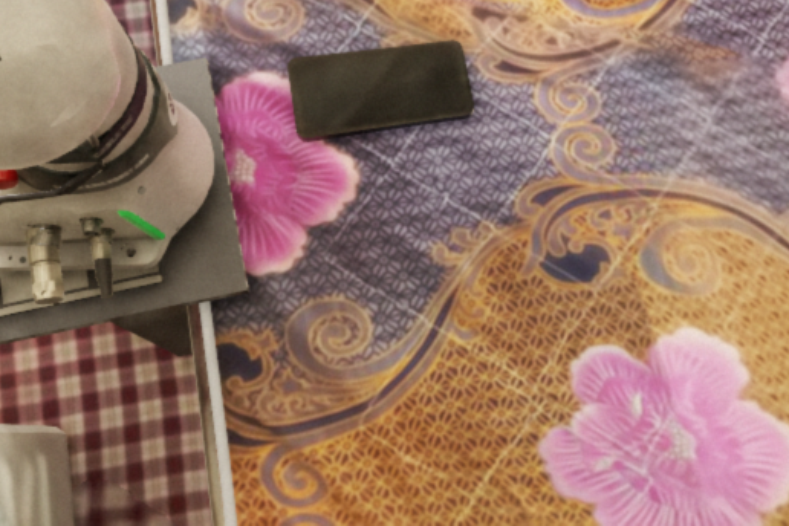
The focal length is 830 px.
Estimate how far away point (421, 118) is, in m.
0.790
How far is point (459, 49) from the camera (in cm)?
80.9
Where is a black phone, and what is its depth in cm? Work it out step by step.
Pixel: (402, 92)
Endpoints: (292, 101), (467, 76)
Size in the image = sqrt((467 - 292)^2 + (101 - 76)^2) = 177 px
True size: about 17.1 cm
Depth = focal length * true size / size in the image = 830 * 17.1 / 177 = 80.2 cm
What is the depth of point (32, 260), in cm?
65.5
